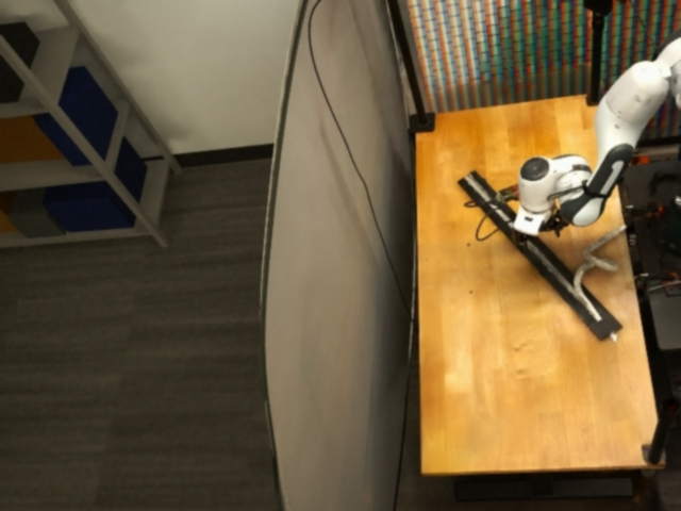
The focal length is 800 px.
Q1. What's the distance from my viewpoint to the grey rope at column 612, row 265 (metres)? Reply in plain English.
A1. Seen from the camera, the grey rope at column 612, row 265 lies at a depth of 2.18 meters.

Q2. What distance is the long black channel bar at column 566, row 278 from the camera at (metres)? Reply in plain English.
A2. From where the picture was taken, the long black channel bar at column 566, row 278 is about 2.23 meters away.

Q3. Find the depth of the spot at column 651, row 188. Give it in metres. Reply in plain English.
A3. The distance from the camera to the spot at column 651, row 188 comes out to 2.32 meters.

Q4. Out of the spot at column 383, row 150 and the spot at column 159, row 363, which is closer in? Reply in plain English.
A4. Out of the spot at column 383, row 150 and the spot at column 159, row 363, closest to the camera is the spot at column 383, row 150.

